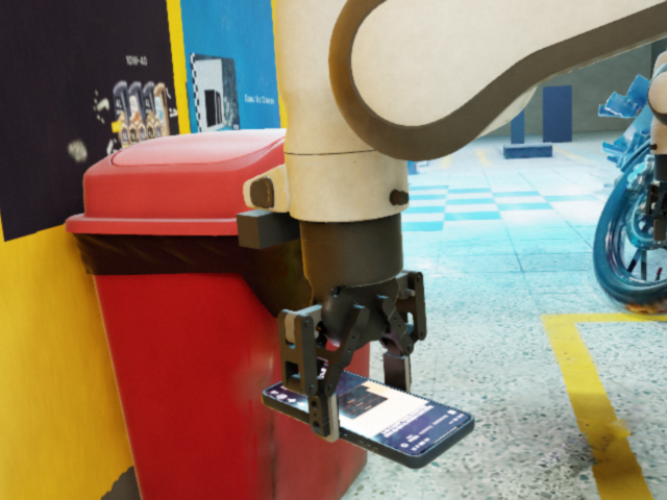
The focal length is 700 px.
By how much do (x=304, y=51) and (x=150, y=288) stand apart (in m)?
0.46

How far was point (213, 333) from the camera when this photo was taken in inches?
31.64

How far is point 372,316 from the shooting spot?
0.53 meters

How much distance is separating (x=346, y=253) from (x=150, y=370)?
46.4 cm

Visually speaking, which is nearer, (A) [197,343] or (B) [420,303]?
(B) [420,303]

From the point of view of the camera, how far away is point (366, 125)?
1.205 feet

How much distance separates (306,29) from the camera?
44.6 cm

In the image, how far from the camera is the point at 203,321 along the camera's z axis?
80.5 centimetres

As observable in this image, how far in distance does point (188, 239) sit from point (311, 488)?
15.43 inches

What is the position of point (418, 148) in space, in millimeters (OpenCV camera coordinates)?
(44, -53, 363)

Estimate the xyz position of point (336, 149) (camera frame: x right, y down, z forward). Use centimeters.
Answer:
(0.2, -6.6, 45.9)

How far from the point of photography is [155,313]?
831mm

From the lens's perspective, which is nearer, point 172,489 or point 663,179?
point 172,489

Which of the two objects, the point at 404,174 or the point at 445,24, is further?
the point at 404,174

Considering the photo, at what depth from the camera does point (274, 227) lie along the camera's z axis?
0.53m

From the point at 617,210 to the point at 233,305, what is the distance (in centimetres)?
160.2

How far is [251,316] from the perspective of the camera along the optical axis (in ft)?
2.58
